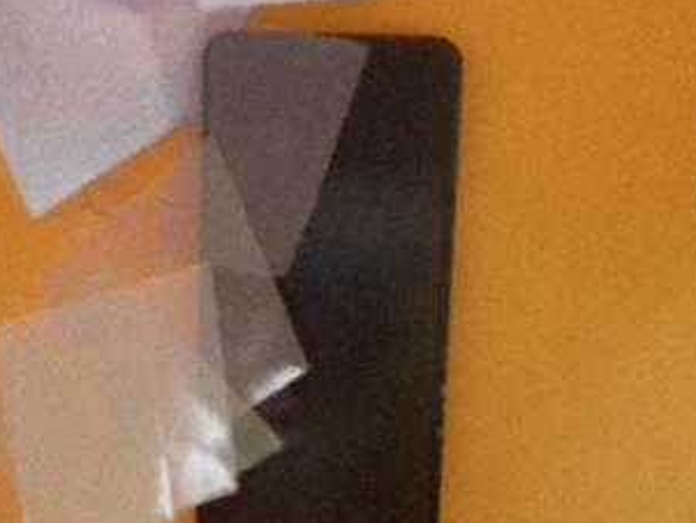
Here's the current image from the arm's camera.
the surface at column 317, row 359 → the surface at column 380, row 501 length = 0.051 m
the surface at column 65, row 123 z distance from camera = 0.158 m
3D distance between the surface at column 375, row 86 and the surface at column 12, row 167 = 0.116 m
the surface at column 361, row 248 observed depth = 0.170 m
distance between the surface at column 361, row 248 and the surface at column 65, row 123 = 0.101 m
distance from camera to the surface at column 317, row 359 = 0.177 m
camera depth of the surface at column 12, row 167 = 0.159 m
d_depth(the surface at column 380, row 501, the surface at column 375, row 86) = 0.032 m
